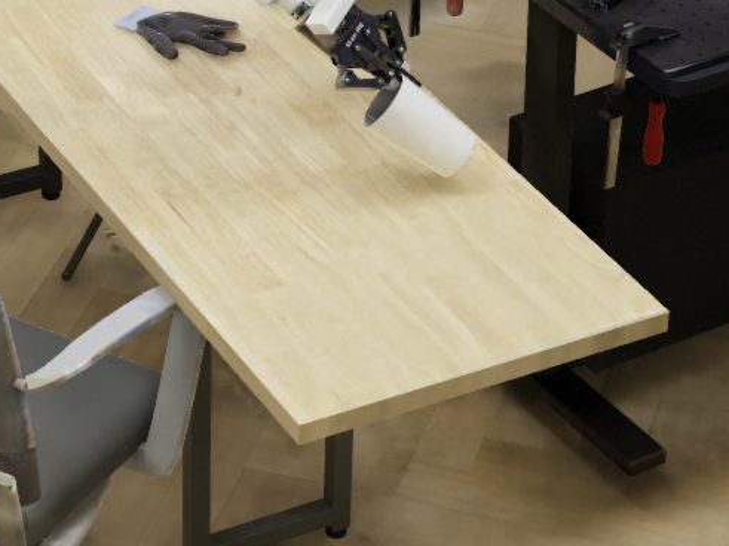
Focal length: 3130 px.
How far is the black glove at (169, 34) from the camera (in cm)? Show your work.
Actual size ≈ 18.7 cm
Edge pixels: (117, 27), (244, 44)
Size in the image = √((244 − 117)² + (44 − 27)²) = 128 px
Depth = focal length × actual size / size in the image = 3130 × 18.7 / 128 = 457.3 cm
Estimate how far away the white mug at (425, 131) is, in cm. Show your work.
Actual size ≈ 14.7 cm
Edge pixels: (375, 94), (464, 161)
Size in the image = √((464 − 375)² + (161 − 94)²) = 111 px
Depth = focal length × actual size / size in the image = 3130 × 14.7 / 111 = 414.5 cm
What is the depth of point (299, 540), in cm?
449.8
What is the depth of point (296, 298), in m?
3.83
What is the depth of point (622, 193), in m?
4.59
